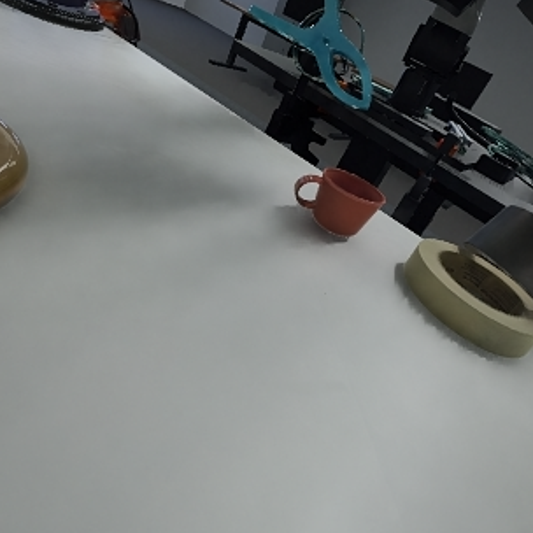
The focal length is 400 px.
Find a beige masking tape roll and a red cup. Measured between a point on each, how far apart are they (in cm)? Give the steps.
Beige masking tape roll: pixel (507, 300), depth: about 34.7 cm
Red cup: pixel (334, 200), depth: about 32.6 cm
Difference in the image plane: about 17.4 cm
Depth difference = 34.7 - 32.6 = 2.1 cm
Straight-line distance = sqrt(difference in the image plane^2 + depth difference^2) = sqrt(17.4^2 + 2.1^2) = 17.5 cm
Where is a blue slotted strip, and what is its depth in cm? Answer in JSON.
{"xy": [323, 42], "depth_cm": 31.3}
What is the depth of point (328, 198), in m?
0.329
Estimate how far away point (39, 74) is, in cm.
36.8
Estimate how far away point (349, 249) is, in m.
0.335
